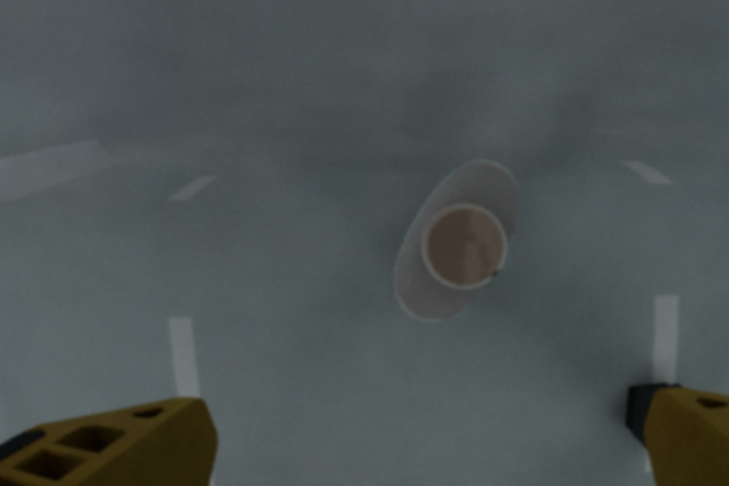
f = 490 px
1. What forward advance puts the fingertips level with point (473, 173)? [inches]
around 4.7in
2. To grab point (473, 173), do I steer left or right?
right
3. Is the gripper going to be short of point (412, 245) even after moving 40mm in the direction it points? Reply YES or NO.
YES
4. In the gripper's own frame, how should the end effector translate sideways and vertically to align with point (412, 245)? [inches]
0.2in left and 0.4in down
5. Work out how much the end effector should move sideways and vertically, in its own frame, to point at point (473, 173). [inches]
0.7in right and 0.6in up
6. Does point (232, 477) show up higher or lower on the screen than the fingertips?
lower
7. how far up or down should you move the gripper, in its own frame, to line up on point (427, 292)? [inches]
1.1in down
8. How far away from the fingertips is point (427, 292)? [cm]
around 10.5cm
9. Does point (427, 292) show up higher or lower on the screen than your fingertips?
higher
